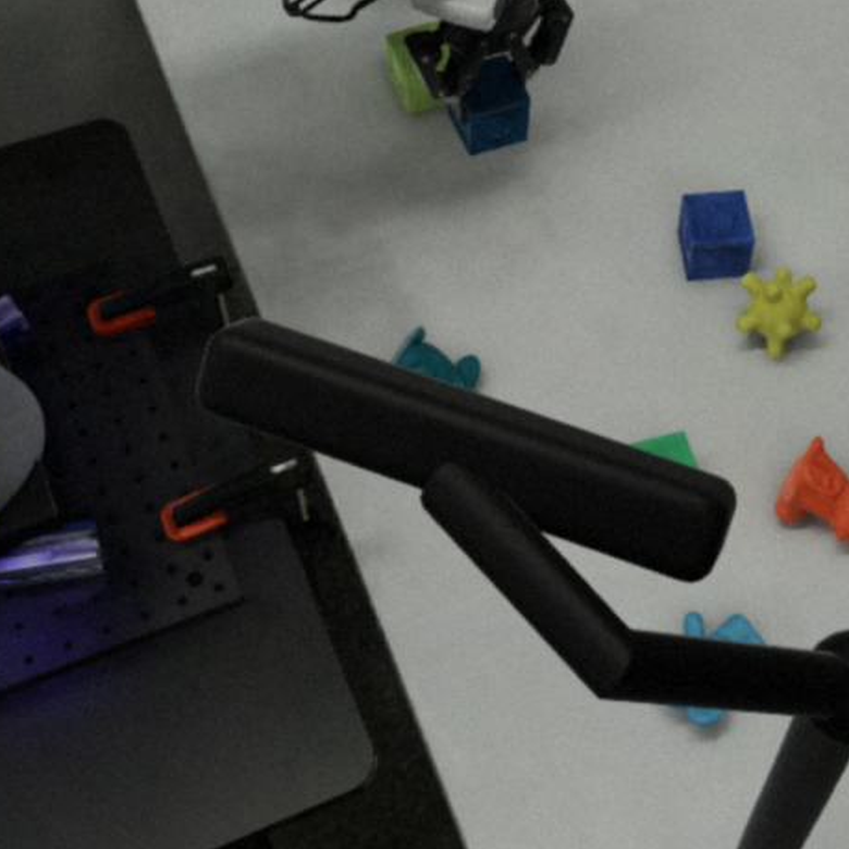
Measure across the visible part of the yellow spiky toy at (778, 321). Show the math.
Real size ≈ 7.3 cm
Edges: (778, 270), (778, 356)
Size in the image = 356 - 270 = 86 px
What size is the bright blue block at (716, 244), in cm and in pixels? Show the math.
Real size ≈ 7.5 cm
Edges: (712, 192), (719, 278)
Size in the image = sqrt((719 - 712)^2 + (278 - 192)^2) = 86 px
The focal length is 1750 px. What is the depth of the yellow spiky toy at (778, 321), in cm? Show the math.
Depth = focal length * real size / size in the image = 1750 * 7.3 / 86 = 148.5 cm
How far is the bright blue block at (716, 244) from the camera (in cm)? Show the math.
Depth = focal length * real size / size in the image = 1750 * 7.5 / 86 = 152.6 cm
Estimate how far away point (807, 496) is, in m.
1.351
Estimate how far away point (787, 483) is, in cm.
137.6
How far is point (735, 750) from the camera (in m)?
1.276
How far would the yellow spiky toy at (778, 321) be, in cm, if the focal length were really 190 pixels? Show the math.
Depth = focal length * real size / size in the image = 190 * 7.3 / 86 = 16.1 cm
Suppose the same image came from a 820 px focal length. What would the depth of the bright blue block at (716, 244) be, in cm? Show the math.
Depth = focal length * real size / size in the image = 820 * 7.5 / 86 = 71.5 cm
